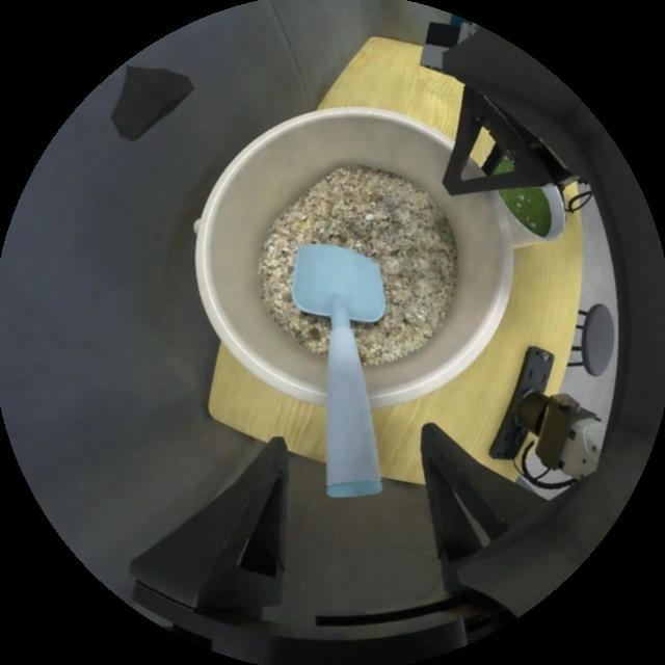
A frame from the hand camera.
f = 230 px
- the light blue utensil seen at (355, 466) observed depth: 9 centimetres
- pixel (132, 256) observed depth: 15 centimetres
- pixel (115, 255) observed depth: 13 centimetres
